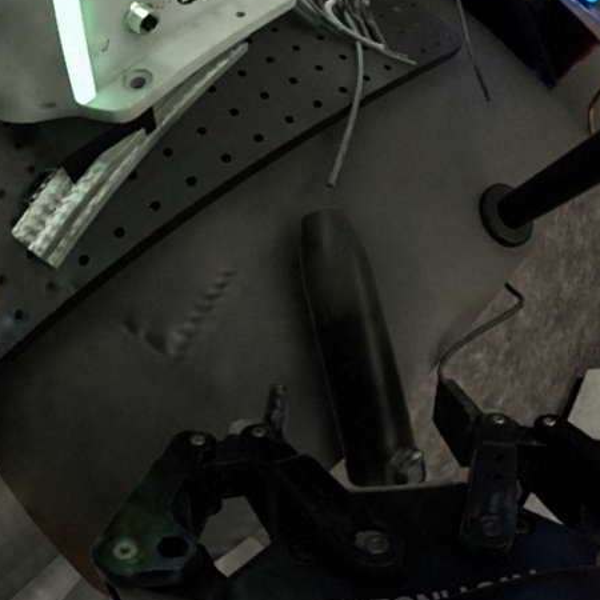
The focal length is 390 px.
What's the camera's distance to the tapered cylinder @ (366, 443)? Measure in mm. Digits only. 180
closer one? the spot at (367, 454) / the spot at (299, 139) spot at (367, 454)
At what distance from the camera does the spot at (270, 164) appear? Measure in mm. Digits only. 237
